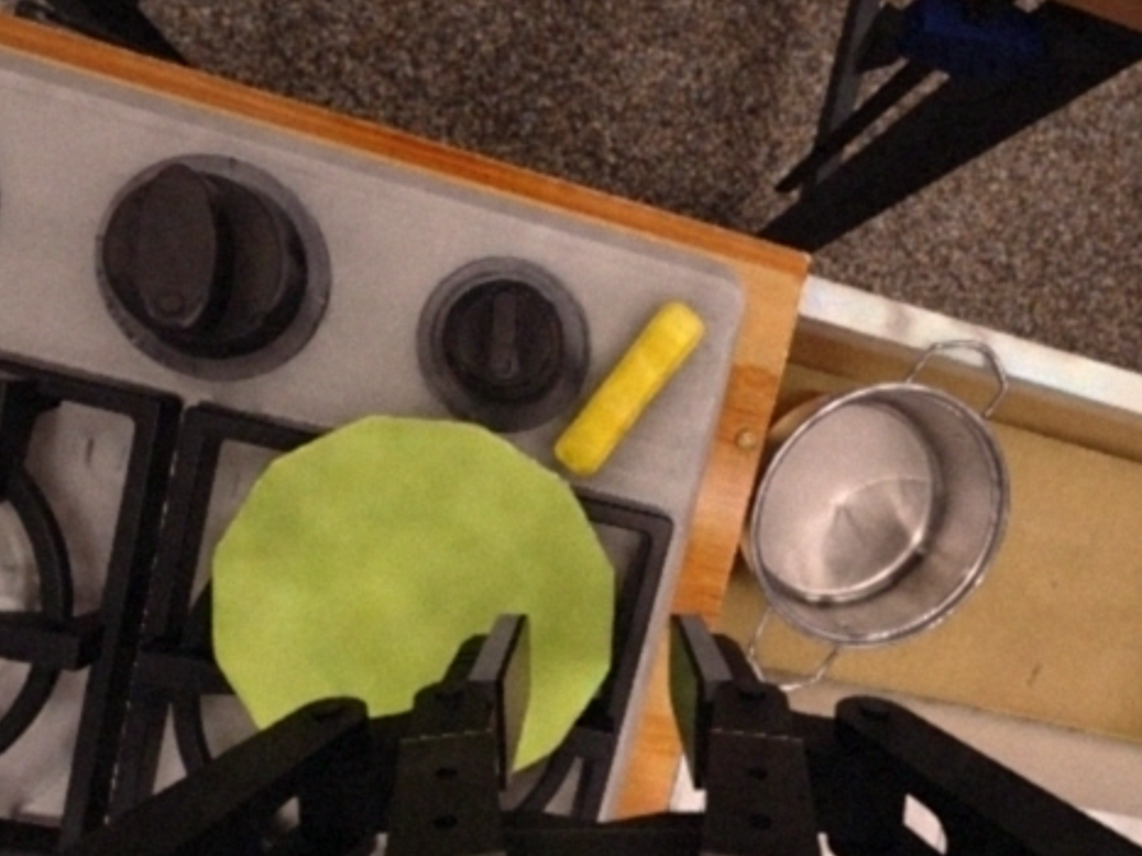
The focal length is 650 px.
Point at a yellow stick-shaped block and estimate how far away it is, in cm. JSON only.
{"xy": [578, 456], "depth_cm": 18.1}
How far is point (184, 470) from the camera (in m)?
0.17
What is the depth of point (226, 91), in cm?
18.2
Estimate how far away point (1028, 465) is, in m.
0.32
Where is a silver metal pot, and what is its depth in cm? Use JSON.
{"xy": [852, 541], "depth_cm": 26.3}
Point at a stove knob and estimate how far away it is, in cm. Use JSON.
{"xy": [233, 243], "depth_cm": 16.4}
